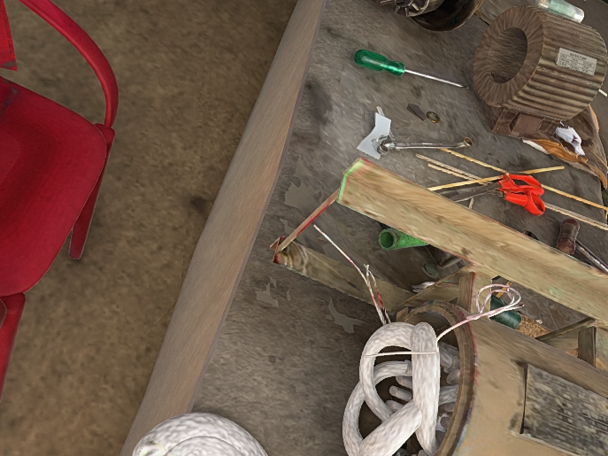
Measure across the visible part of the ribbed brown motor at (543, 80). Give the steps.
Real size ≈ 23.3 cm
Edge pixels: (497, 16), (570, 117)
Apparent size = √((570 − 497)² + (117 − 16)²) = 125 px
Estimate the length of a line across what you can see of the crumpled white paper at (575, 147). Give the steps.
Real size ≈ 8.2 cm
Edge pixels: (560, 127), (586, 161)
Apparent size = √((586 − 560)² + (161 − 127)²) = 43 px
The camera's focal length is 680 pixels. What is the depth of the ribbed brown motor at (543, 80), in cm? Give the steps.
Distance = focal length × real size ÷ apparent size = 680 × 23.3 ÷ 125 = 126.8 cm
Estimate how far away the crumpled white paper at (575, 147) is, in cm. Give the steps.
Distance = focal length × real size ÷ apparent size = 680 × 8.2 ÷ 43 = 129.7 cm
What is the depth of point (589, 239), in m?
1.19
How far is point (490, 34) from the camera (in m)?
1.30
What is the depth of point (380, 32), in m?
1.32
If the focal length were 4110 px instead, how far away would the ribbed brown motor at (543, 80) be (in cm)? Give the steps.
Distance = focal length × real size ÷ apparent size = 4110 × 23.3 ÷ 125 = 766.1 cm
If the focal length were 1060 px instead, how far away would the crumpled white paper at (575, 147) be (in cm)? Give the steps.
Distance = focal length × real size ÷ apparent size = 1060 × 8.2 ÷ 43 = 202.1 cm
